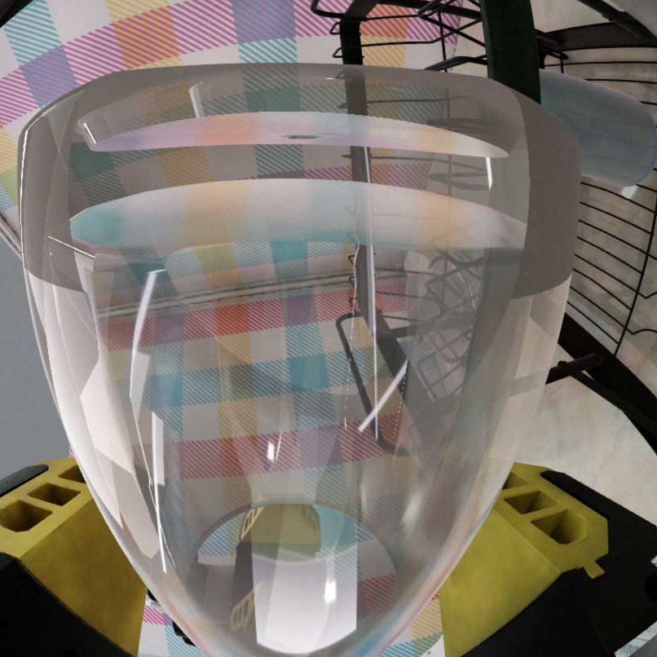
Is the black dish rack at pixel column 501, row 16 at less than 0.04 metres from the camera?
Nope
Where along the depth axis is the spot at column 402, row 639, counting from the camera? Round it.
I'd say 0.50 metres.
What's the camera depth reading for the clear glass at pixel column 229, row 343? Round it.
About 0.08 metres from the camera.
